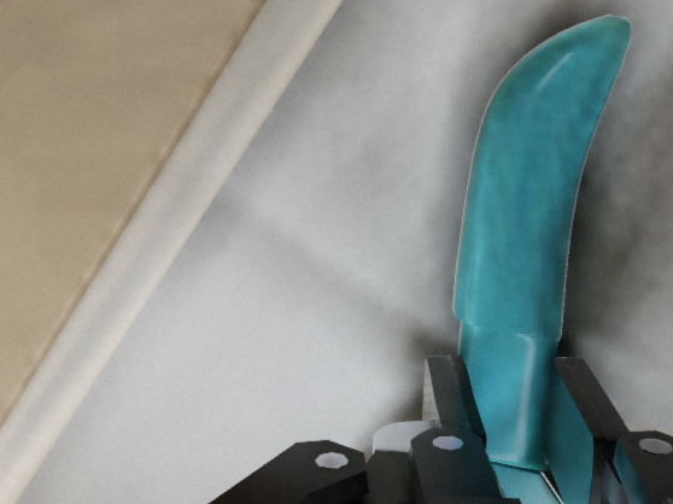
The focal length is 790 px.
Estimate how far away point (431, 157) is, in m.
0.167
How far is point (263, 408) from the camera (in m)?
0.187
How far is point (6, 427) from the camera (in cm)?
8.0
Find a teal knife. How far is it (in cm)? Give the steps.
Location: (545, 180)
Endpoints: (462, 222), (570, 242)
Size in pixels = sqrt((570 - 462)^2 + (242 - 222)^2) = 110 px
Real size: about 2.1 cm
Depth = focal length * real size / size in pixels = 790 * 2.1 / 110 = 15.1 cm
